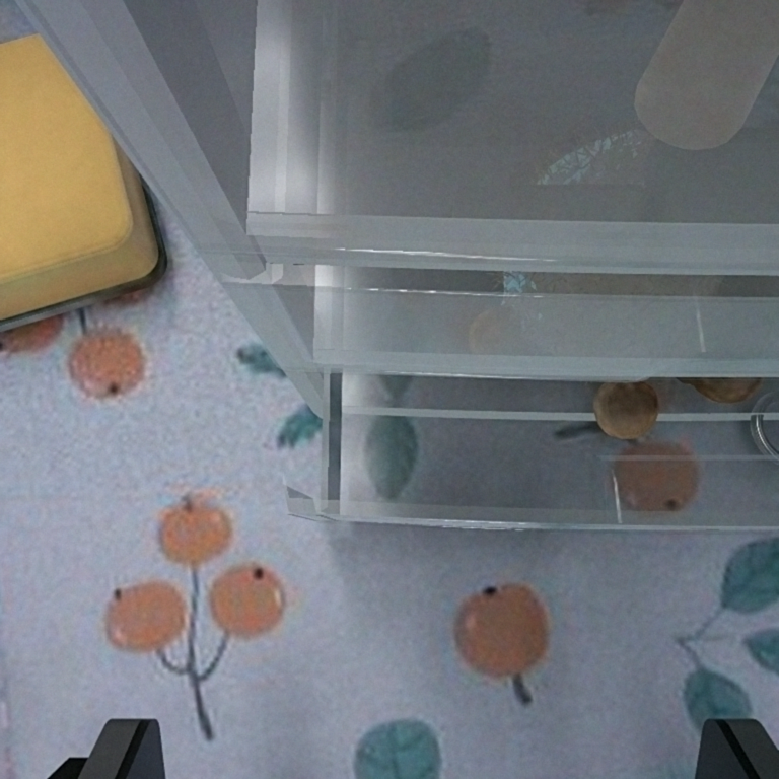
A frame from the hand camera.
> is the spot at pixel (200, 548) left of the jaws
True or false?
true
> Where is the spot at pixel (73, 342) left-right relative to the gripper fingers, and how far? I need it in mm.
102mm left
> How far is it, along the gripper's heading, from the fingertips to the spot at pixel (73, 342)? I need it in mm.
119mm
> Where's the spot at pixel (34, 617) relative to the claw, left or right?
left
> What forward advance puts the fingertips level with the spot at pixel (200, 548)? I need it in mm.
88mm
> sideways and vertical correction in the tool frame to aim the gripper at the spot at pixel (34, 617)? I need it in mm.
106mm left, then 32mm down
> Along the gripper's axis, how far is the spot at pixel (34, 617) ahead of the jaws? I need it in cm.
7.9cm
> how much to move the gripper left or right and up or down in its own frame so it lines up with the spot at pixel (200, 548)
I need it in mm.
60mm left, then 15mm down
